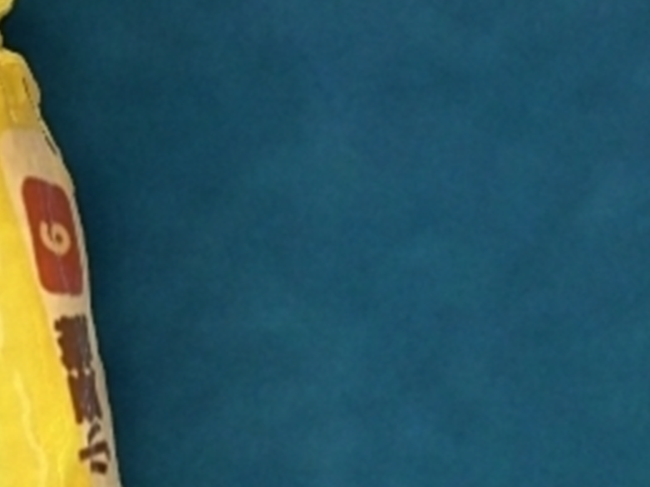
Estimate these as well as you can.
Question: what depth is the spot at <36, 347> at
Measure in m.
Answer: 0.233m.

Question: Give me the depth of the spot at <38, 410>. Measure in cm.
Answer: 23.4cm.

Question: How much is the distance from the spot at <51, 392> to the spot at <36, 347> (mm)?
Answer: 9mm.

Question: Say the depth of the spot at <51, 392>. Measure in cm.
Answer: 23.5cm.

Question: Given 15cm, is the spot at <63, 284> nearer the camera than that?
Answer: No.

